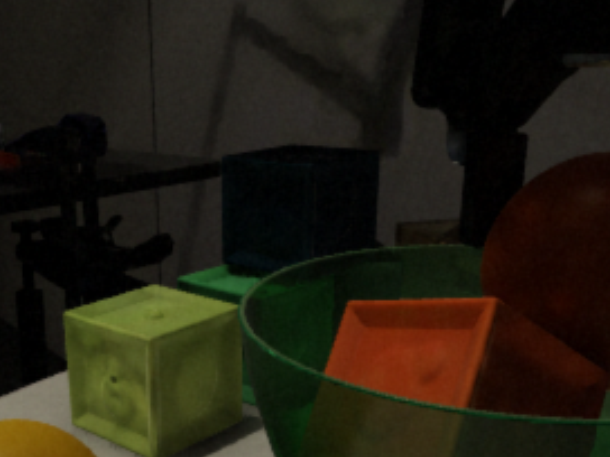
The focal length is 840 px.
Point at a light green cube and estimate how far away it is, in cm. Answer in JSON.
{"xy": [151, 388], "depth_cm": 32.2}
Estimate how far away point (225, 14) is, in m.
1.562
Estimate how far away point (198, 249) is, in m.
1.798
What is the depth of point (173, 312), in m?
0.357
